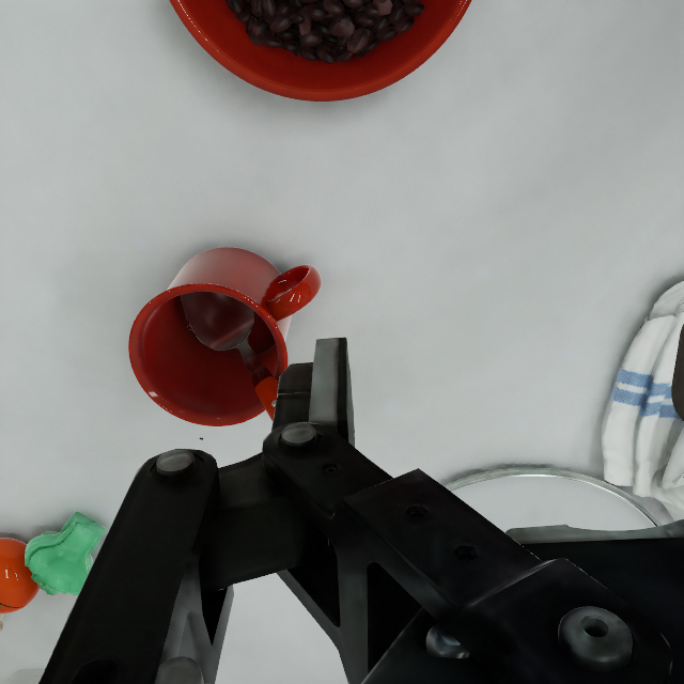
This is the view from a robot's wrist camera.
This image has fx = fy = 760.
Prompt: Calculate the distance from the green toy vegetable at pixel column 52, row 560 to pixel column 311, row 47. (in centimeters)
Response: Approx. 40.8 centimeters.

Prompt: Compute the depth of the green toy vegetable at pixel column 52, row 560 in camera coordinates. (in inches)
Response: Approx. 22.3 inches.

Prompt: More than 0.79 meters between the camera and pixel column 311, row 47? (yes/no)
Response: No.

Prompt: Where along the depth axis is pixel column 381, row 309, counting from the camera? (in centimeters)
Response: Approx. 50.5 centimeters.

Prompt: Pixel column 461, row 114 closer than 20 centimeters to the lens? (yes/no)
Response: No.

